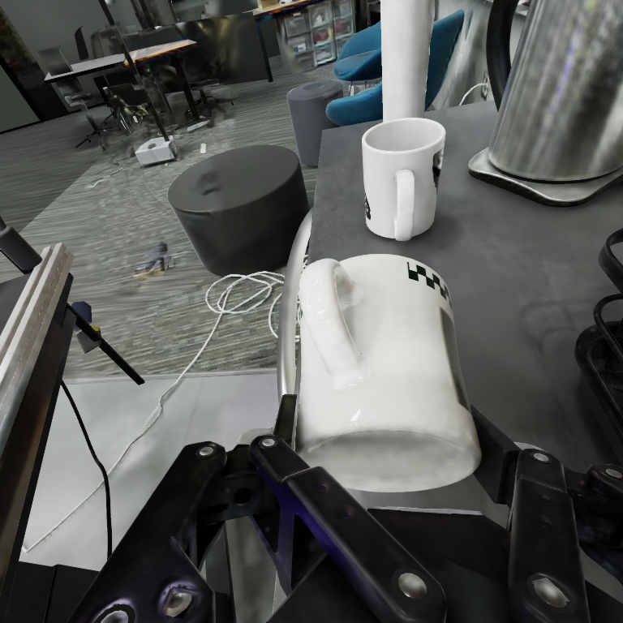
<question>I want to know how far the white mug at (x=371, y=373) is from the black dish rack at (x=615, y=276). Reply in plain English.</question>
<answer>roughly 145mm</answer>
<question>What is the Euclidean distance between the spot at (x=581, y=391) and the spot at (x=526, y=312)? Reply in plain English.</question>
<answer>About 81mm, straight-line.</answer>
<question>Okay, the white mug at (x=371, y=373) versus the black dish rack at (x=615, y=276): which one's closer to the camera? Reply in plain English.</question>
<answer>Going with the white mug.</answer>
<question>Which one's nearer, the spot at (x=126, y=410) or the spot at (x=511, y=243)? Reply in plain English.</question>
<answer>The spot at (x=511, y=243).</answer>
